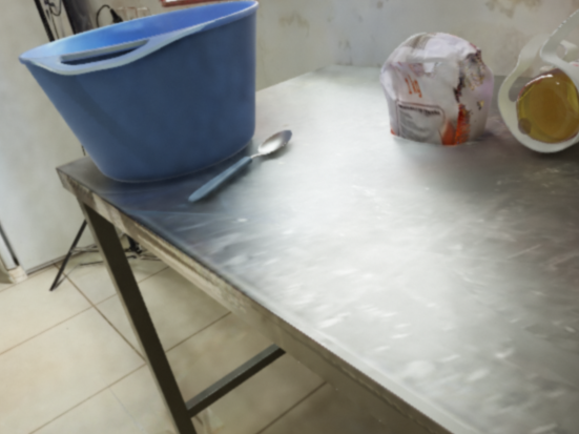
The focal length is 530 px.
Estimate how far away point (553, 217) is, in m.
0.452
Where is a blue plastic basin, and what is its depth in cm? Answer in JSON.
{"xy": [176, 78], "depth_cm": 61.6}
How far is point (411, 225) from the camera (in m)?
0.483
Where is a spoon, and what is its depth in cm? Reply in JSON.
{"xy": [273, 143], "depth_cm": 73.2}
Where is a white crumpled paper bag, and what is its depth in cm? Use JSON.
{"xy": [420, 89], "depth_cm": 61.9}
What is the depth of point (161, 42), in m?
0.570
